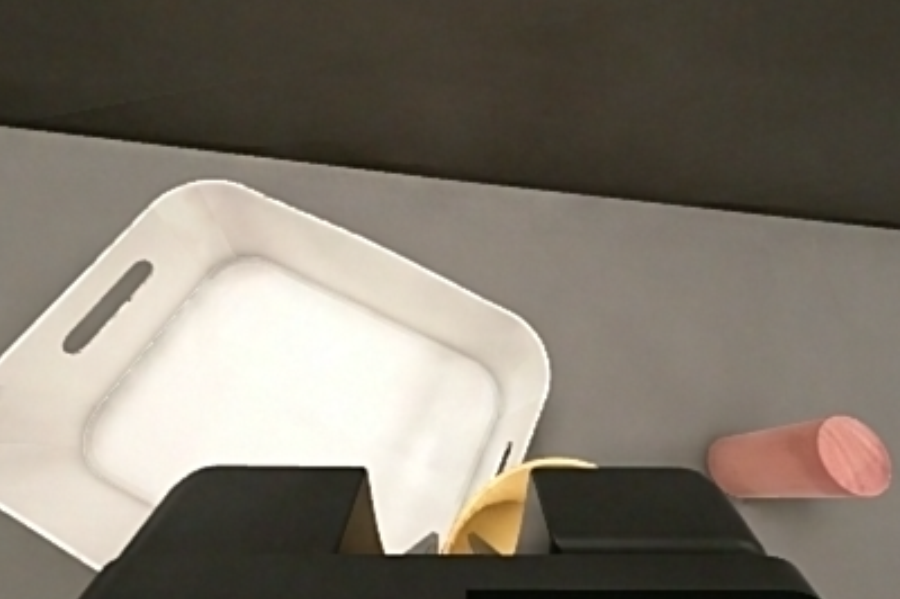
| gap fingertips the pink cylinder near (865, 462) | 26.1 centimetres. |
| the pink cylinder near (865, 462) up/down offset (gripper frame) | 5.6 centimetres down. |
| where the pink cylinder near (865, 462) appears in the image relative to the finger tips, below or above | Above. |
